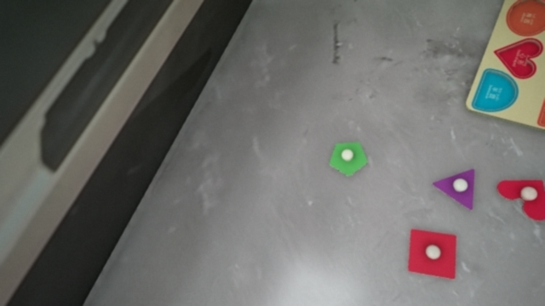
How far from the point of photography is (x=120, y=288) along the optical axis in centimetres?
44.2

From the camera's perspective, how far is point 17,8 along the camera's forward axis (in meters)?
0.298

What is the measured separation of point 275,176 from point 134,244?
193 millimetres

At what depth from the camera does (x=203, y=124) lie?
50.4 centimetres

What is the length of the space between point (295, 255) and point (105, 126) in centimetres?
25.1

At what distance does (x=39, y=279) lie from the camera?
0.397m

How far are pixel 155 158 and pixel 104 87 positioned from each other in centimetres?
13.5

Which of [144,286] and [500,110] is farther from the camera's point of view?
[144,286]

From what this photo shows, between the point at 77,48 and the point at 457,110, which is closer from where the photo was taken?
the point at 77,48

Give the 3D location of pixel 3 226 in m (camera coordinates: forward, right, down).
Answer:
(0.343, -0.246, 0.068)

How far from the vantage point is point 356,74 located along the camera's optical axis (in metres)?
0.473

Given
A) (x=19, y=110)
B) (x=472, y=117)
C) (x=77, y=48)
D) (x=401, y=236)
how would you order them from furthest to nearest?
(x=472, y=117) → (x=401, y=236) → (x=77, y=48) → (x=19, y=110)

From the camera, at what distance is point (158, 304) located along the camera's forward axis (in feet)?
1.383

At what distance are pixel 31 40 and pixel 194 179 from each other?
229mm

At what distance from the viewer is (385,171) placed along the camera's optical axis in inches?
16.31

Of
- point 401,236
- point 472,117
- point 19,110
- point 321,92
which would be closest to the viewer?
point 19,110

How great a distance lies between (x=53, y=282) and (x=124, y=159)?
0.509 feet

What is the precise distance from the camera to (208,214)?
450 millimetres

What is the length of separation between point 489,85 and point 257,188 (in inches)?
11.31

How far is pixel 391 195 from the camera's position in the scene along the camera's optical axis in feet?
1.320

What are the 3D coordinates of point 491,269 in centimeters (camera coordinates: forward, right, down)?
(35.1, 20.6, 11.0)

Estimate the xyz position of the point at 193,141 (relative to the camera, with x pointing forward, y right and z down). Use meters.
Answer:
(0.498, -0.105, -0.015)

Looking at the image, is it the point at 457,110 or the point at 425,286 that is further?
the point at 457,110
